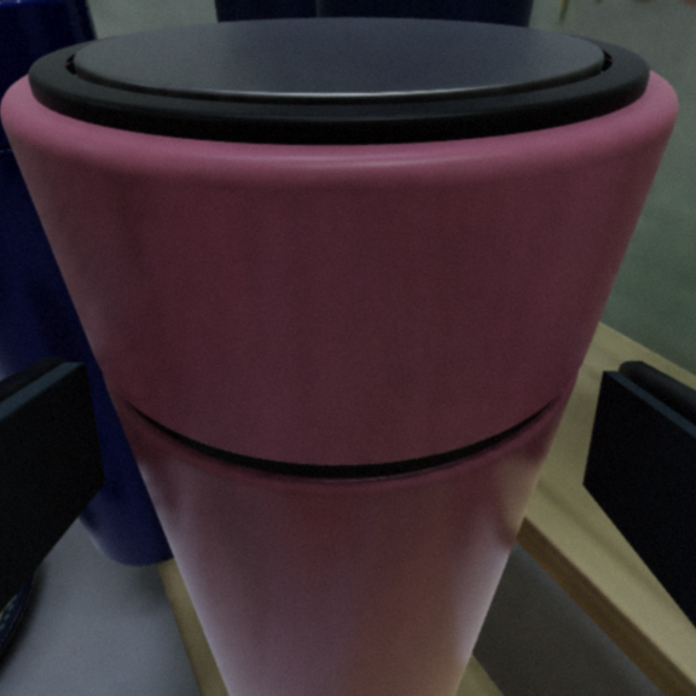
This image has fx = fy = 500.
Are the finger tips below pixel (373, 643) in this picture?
No.

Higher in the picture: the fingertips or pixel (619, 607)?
The fingertips are higher in the picture.

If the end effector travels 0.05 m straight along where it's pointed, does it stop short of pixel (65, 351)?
yes

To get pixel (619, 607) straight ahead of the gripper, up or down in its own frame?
Go down.

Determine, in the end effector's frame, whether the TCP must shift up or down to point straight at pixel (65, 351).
Move down.

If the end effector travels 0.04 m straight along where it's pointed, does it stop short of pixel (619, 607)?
no

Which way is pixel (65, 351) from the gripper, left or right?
The answer is left.

